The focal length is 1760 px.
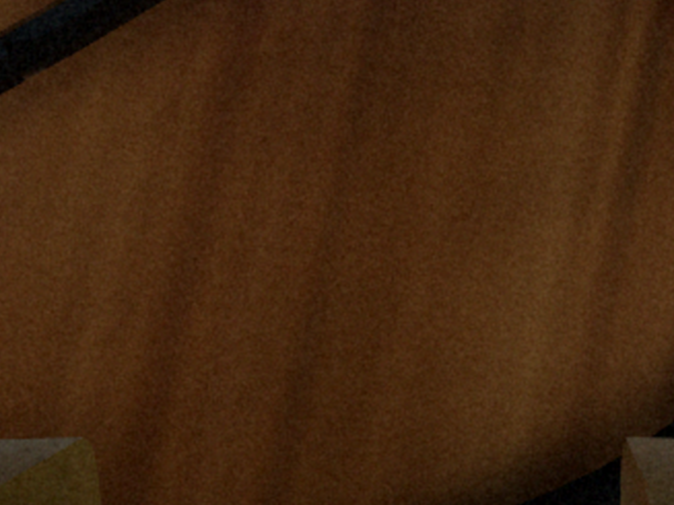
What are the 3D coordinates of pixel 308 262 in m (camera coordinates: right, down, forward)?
(-0.002, 0.001, 0.135)

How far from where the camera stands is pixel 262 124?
0.136m

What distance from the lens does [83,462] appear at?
0.324 ft

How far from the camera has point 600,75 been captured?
13.5cm

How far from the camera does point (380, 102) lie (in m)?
0.136

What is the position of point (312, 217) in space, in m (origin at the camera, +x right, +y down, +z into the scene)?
(-0.002, -0.003, 0.135)

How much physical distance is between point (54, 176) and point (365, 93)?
2.4cm

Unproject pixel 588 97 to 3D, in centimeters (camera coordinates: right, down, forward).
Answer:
(1.9, -1.2, 13.5)

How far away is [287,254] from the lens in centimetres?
13.5

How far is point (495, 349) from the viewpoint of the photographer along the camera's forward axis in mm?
134

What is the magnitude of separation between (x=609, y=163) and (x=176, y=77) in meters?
0.034

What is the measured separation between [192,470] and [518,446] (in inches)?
0.96

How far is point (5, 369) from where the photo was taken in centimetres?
13.5

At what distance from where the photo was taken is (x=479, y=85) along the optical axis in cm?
13.5

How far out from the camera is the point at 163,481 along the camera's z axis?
13.4cm
